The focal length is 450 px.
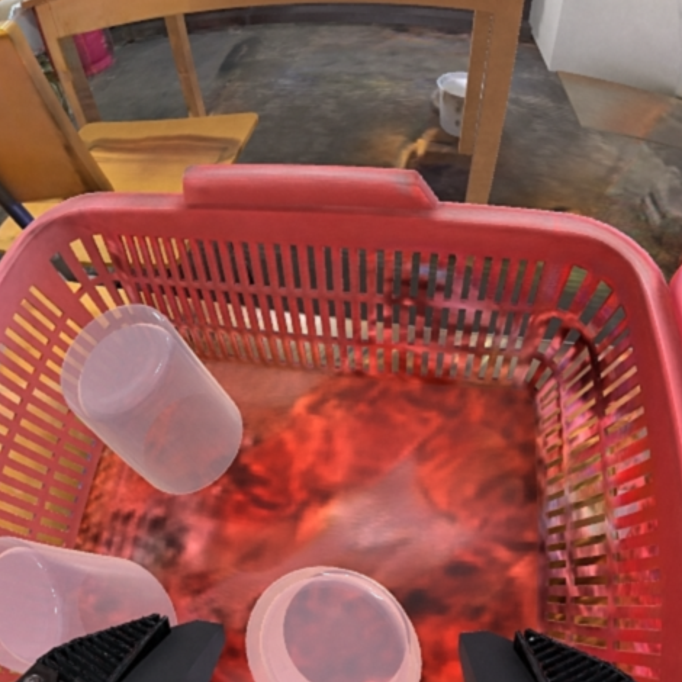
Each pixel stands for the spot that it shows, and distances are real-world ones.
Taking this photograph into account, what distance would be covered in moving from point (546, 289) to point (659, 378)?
7.1 centimetres

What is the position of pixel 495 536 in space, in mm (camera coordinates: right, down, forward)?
(74, 98, 201)

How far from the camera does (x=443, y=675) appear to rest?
0.167m

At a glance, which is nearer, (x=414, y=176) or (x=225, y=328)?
(x=414, y=176)

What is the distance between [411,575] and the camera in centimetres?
19.5

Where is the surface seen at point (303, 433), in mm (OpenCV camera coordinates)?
(-20, 49, 240)

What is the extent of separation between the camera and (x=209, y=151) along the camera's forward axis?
2.159ft

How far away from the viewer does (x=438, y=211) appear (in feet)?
0.574

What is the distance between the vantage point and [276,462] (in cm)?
23.2

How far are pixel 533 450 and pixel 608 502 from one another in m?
0.075

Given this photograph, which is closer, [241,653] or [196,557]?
[241,653]

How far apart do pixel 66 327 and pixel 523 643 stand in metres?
0.250

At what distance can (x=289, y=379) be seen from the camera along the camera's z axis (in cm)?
25.8

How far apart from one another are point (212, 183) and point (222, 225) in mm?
21

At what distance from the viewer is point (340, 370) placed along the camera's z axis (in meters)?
0.256

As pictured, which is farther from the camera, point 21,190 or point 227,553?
point 21,190

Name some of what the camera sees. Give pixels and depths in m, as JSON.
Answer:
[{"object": "translucent cup", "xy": [370, 675], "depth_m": 0.103}, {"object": "red plastic basket", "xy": [430, 537], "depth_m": 0.205}]

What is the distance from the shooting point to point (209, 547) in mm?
208
